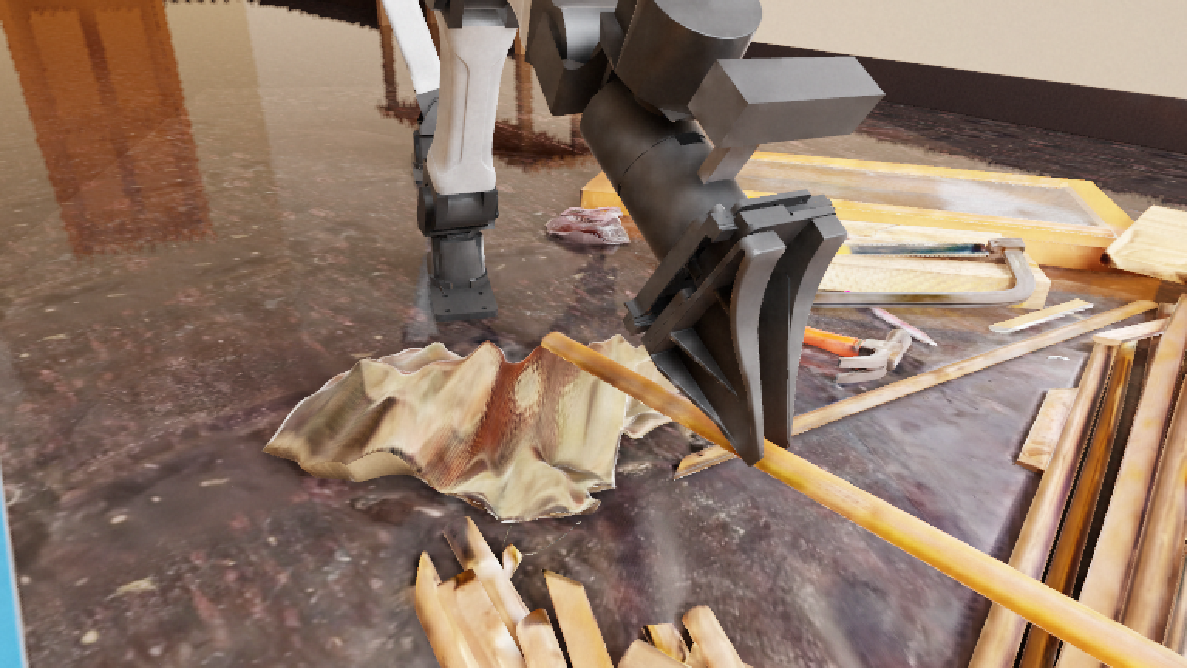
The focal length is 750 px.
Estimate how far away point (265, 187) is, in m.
1.241
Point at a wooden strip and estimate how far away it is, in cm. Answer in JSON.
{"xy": [1042, 443], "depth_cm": 62.6}
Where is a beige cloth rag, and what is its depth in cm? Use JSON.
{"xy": [530, 439], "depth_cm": 58.2}
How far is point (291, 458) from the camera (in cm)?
58.5
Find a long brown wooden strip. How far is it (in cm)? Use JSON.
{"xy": [1088, 639], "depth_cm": 26.5}
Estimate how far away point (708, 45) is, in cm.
33.2
